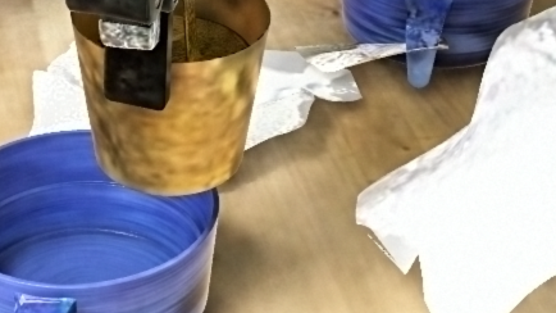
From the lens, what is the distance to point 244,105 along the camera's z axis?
52.5 cm

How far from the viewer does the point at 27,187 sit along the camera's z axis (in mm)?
628

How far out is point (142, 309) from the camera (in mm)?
554

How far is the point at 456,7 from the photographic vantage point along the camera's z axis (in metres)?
0.75

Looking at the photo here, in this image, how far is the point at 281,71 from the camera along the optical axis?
2.530ft

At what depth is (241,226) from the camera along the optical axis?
659mm

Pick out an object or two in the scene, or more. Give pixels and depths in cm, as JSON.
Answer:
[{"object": "white paper napkin", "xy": [331, 77], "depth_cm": 76.5}, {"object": "blue cup", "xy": [42, 272], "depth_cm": 61.9}]

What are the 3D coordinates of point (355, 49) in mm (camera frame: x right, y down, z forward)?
(40, -55, 774)

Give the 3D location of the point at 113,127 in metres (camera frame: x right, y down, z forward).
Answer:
(-0.057, -0.010, 0.520)

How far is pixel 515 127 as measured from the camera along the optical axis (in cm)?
56.2

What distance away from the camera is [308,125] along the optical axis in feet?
2.40
